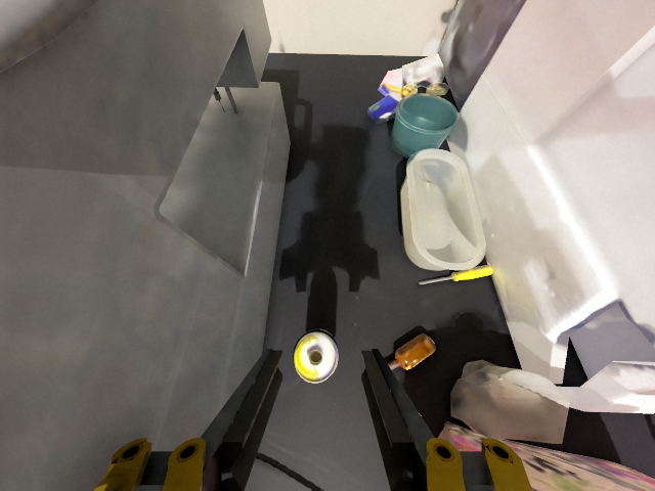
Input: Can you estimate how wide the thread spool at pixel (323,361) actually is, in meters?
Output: 0.033 meters
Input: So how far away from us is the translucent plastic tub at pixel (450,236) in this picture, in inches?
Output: 12.2 inches
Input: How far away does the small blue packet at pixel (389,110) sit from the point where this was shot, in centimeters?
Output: 42.2 centimeters
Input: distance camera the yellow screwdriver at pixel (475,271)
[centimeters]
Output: 27.3 centimeters
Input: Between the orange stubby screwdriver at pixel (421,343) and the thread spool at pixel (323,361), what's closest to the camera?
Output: the thread spool
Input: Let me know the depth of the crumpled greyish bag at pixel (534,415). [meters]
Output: 0.166 meters
